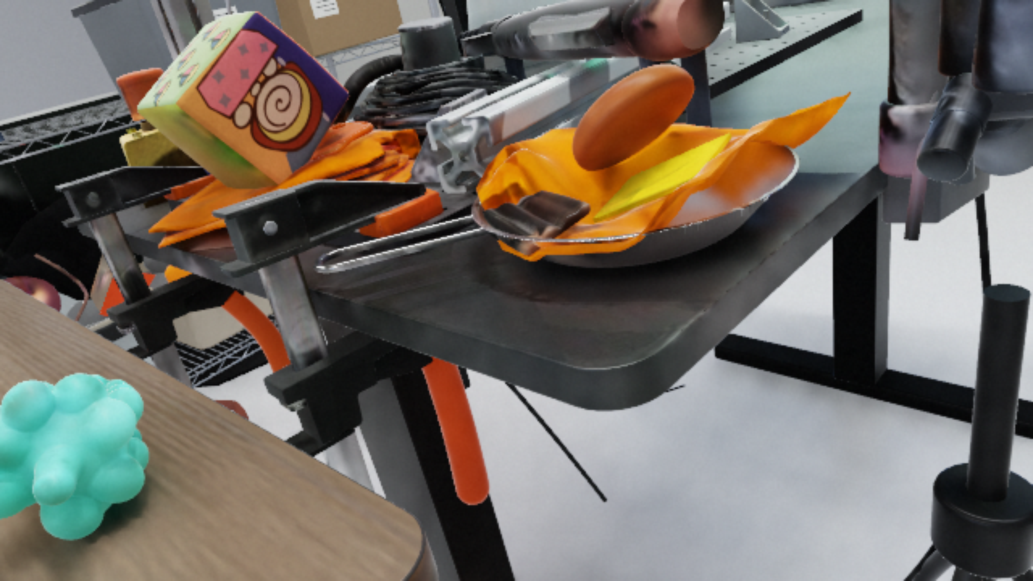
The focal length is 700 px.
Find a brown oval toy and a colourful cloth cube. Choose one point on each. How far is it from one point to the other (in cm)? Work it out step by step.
Brown oval toy: at (614, 142), depth ~ 31.6 cm
Colourful cloth cube: at (267, 87), depth ~ 40.7 cm
Gap across the image ~ 19.7 cm
Depth gap = 40.7 - 31.6 = 9.1 cm
Straight-line distance = sqrt(gap across the image**2 + depth gap**2) = sqrt(19.7**2 + 9.1**2) = 21.7 cm
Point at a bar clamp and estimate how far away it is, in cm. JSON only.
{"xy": [320, 213], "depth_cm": 31.9}
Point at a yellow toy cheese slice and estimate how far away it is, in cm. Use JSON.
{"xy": [652, 188], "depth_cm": 28.6}
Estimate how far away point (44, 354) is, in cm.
33.2
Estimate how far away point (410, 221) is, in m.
0.338
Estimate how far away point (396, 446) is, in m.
0.529
